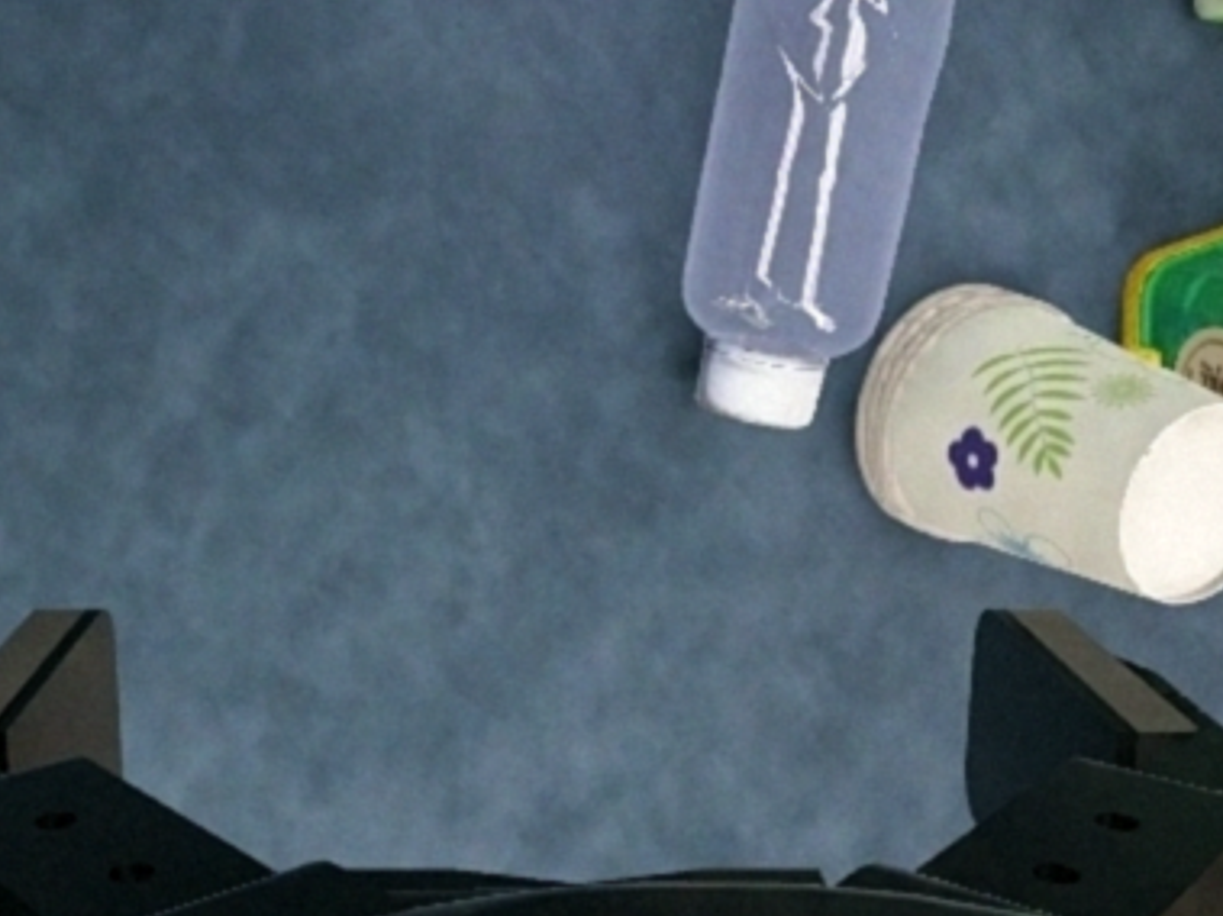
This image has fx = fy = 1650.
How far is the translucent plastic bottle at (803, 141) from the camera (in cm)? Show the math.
Physical size ≈ 5.2 cm
Opposite edges: (710, 125), (916, 162)
Apparent size = √((916 − 710)² + (162 − 125)²) = 209 px
Distance = focal length × physical size ÷ apparent size = 1650 × 5.2 ÷ 209 = 41.1 cm
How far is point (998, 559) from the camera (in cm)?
53.3
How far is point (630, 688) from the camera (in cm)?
49.4
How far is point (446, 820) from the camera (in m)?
0.485
